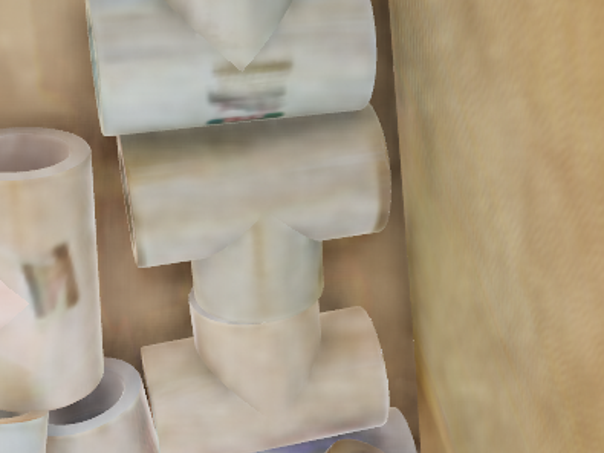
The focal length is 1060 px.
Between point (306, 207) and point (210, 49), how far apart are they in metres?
0.04

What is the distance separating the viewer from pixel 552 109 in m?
0.18

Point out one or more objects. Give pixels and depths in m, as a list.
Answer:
- white tee fitting [236, 52]: 0.228 m

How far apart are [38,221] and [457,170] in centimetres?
9.5

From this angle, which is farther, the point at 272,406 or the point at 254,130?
the point at 272,406

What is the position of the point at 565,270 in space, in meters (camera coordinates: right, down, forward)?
(0.048, 0.008, 0.194)

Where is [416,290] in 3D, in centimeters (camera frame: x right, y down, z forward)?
(3.2, 1.8, 30.0)

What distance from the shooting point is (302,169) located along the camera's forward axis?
246 mm

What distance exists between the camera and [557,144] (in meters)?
0.19

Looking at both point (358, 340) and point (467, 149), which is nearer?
point (467, 149)

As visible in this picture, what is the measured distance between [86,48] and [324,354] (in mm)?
98

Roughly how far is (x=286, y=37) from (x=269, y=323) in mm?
71

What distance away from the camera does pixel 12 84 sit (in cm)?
25.3

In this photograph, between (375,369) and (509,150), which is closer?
(509,150)

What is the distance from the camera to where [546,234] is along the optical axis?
19.9 centimetres

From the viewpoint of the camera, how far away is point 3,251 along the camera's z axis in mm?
236

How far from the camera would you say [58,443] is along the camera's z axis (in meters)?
0.26

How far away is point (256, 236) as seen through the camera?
0.25 meters
